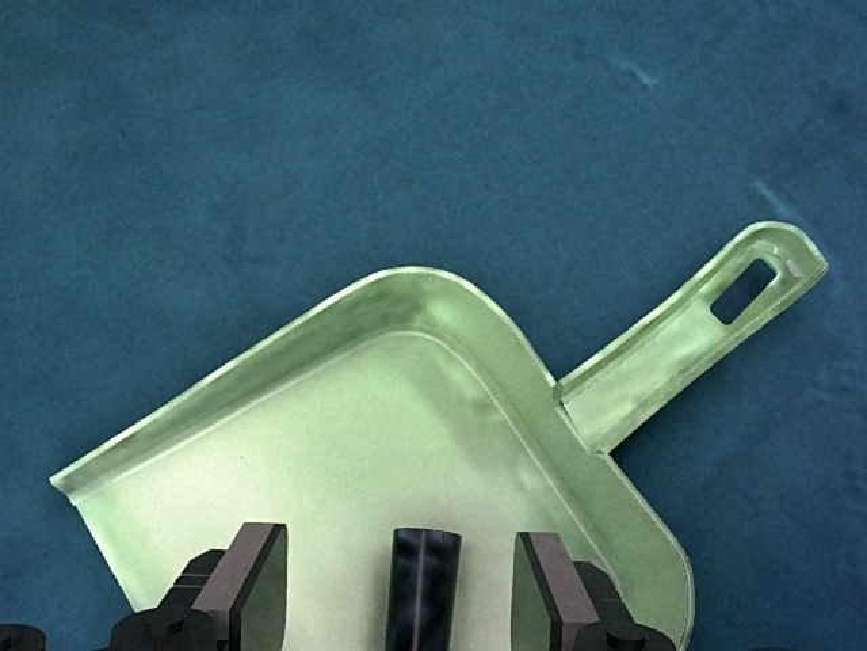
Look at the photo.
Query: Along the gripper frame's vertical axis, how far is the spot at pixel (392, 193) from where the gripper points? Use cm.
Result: Up 6.8 centimetres.
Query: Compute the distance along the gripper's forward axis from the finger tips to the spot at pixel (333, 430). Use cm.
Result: Around 8.0 centimetres.
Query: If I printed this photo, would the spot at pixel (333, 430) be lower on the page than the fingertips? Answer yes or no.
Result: No.
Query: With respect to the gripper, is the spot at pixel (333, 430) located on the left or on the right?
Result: Left.
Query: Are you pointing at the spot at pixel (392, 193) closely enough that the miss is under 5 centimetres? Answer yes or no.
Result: No.
